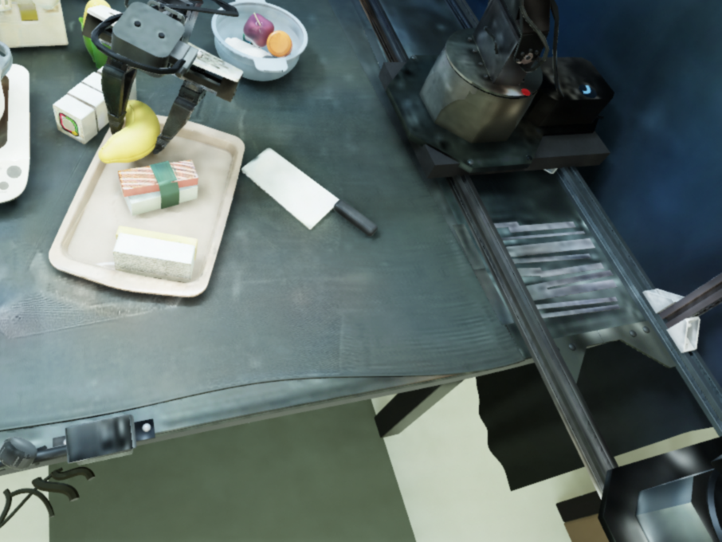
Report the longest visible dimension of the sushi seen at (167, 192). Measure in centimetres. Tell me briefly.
Roughly 7.6 cm.
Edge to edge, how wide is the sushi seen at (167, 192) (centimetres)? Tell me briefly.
Around 4.7 cm, I'd say.
